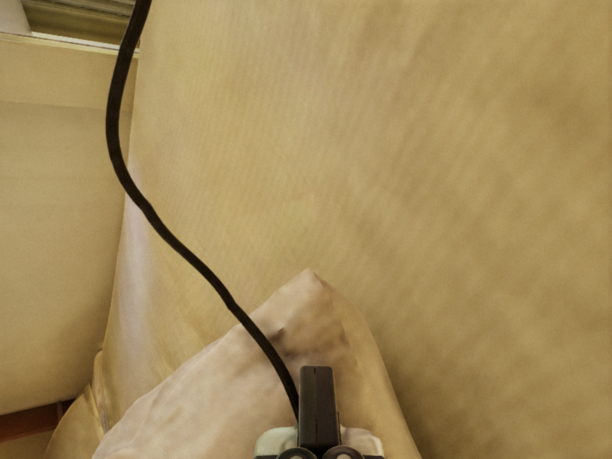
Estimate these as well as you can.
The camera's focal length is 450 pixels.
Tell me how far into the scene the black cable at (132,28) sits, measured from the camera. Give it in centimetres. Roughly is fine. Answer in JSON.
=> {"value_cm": 13}
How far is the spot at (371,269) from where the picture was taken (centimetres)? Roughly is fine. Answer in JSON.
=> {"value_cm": 24}
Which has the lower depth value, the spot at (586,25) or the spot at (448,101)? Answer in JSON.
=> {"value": "spot at (586,25)"}
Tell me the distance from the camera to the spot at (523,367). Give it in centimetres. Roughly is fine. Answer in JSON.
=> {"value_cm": 17}
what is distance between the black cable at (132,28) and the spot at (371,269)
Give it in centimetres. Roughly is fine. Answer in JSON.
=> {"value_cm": 16}
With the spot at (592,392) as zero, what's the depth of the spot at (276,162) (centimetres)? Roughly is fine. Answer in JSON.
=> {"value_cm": 19}
